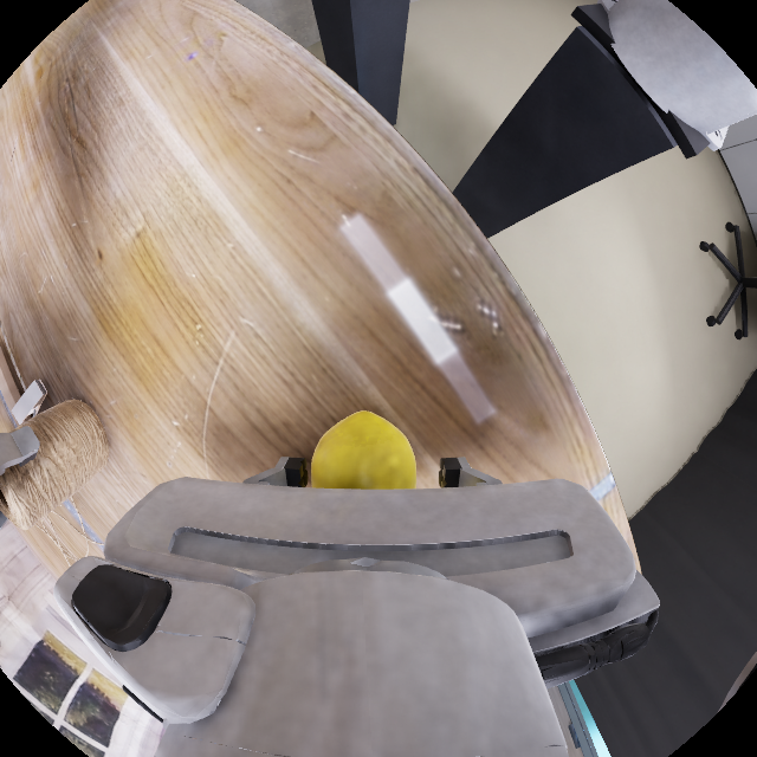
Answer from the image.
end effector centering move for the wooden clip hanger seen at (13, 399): left: 376 millimetres and up: 31 millimetres
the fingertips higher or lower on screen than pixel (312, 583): higher
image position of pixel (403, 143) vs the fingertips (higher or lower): higher
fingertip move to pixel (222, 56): left: 114 millimetres, up: 299 millimetres and forward: 21 millimetres
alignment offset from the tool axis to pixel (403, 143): right: 19 millimetres and up: 196 millimetres
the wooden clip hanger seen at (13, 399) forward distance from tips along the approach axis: 6 millimetres
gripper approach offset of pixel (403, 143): 21 millimetres
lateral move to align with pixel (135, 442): left: 191 millimetres
